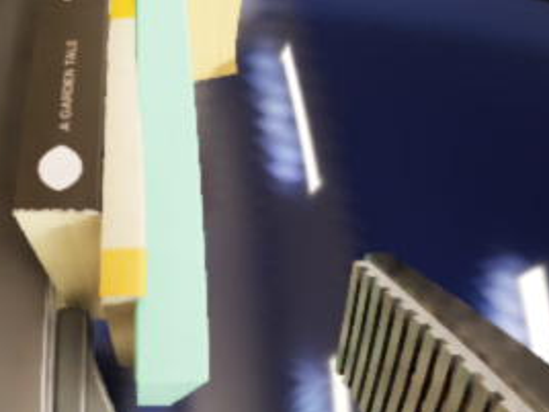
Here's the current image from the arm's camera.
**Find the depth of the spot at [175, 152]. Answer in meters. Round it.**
0.13 m

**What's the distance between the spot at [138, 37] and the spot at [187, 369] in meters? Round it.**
0.10 m

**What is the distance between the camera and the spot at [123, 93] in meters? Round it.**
0.14 m

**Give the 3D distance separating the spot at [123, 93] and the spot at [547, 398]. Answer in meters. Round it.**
0.13 m

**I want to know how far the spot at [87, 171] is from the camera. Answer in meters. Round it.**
0.13 m

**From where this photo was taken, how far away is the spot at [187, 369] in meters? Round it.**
0.11 m

